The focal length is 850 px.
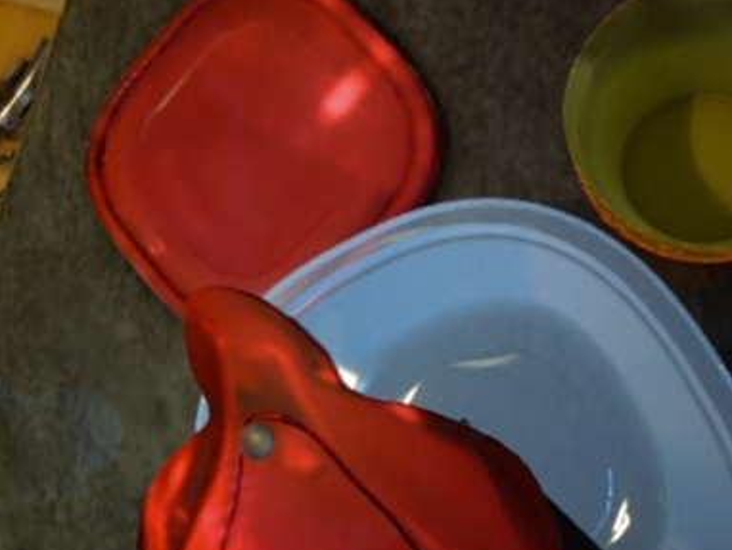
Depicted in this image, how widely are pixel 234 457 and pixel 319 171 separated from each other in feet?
0.48

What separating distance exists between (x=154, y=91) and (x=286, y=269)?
0.382 feet

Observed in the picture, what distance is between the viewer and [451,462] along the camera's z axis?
27.9 centimetres

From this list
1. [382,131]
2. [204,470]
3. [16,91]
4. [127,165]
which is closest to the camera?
[204,470]

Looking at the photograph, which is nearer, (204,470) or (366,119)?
(204,470)

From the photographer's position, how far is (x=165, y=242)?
40.7cm

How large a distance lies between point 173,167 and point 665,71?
228mm

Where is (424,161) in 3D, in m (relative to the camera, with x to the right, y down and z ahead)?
(0.025, -0.049, 0.373)

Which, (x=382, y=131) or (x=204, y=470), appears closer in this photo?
(x=204, y=470)

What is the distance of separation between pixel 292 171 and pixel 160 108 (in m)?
0.08

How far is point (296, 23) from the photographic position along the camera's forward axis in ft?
1.30

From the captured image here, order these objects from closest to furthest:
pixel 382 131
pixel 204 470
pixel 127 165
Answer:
pixel 204 470
pixel 382 131
pixel 127 165

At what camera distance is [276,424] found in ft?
0.96

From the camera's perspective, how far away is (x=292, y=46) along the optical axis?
1.299ft

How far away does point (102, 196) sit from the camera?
419 mm

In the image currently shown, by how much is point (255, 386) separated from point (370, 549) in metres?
0.06

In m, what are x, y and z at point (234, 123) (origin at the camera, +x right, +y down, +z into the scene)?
(-0.063, -0.073, 0.404)

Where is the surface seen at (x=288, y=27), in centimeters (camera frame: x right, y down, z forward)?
(-3.7, -11.7, 39.6)

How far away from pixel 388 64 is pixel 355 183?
55 mm

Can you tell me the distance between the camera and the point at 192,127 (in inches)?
16.15

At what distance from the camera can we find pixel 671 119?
31.8 cm

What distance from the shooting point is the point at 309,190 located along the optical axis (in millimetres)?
391

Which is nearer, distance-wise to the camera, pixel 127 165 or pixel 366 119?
pixel 366 119
